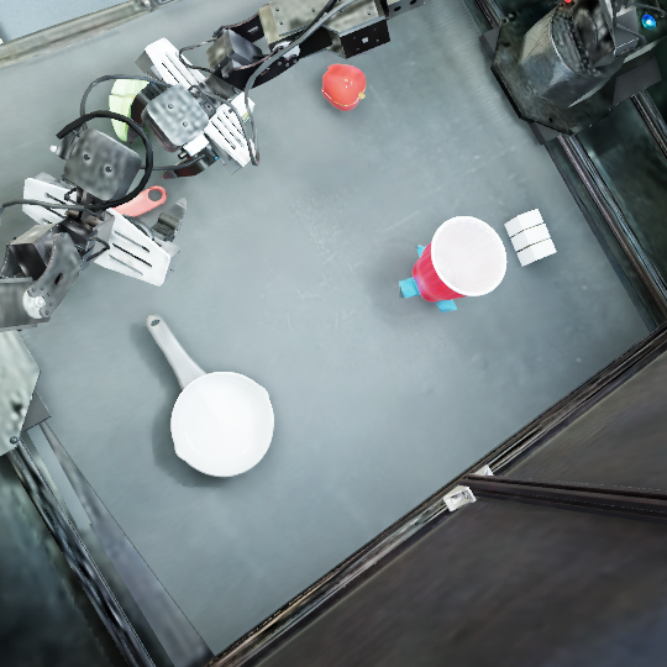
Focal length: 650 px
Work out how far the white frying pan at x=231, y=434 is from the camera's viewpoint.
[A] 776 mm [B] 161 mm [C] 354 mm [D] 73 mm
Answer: [A] 776 mm
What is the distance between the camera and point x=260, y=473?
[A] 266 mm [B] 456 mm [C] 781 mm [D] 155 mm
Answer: [C] 781 mm
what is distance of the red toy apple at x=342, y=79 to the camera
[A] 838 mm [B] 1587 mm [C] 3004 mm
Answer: [A] 838 mm
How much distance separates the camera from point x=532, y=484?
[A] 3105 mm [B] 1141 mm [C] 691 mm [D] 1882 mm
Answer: [C] 691 mm
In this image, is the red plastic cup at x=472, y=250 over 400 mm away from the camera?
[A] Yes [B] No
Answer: [A] Yes
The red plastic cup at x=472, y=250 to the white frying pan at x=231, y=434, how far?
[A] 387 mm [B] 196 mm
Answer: [A] 387 mm
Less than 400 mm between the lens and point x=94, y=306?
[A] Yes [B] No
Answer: [B] No
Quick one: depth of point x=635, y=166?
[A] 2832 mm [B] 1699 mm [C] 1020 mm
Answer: [C] 1020 mm
